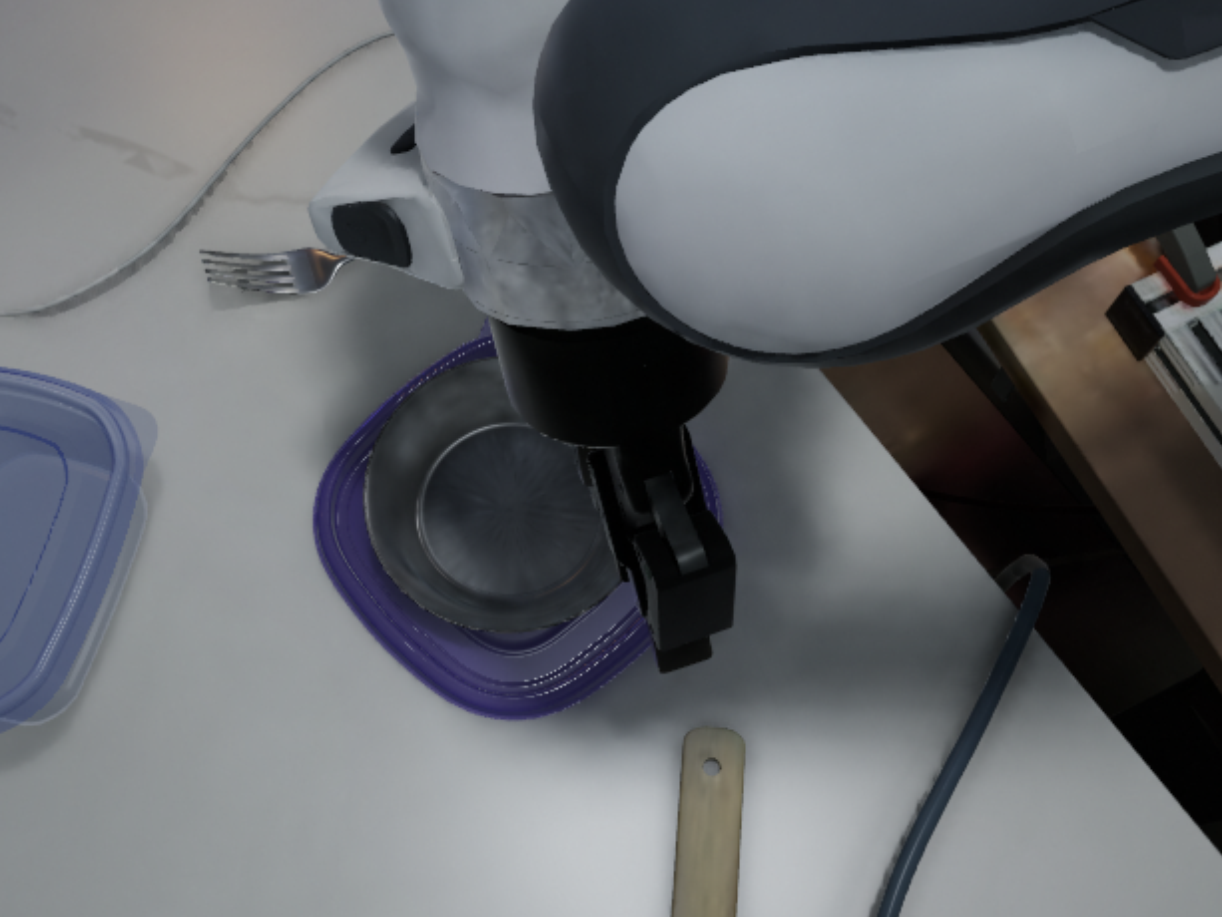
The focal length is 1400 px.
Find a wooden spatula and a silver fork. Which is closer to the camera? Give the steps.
Wooden spatula: at (714, 872), depth ≈ 58.7 cm
Silver fork: at (315, 276), depth ≈ 71.0 cm
Comparison: 58.7 < 71.0
Closer to the camera: wooden spatula
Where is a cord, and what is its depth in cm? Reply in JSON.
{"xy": [1005, 660], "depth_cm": 59.8}
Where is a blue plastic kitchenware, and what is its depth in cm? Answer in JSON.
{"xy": [16, 491], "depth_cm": 60.3}
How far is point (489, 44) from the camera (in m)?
0.341
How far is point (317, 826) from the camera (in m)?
0.613
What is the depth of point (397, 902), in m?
0.600
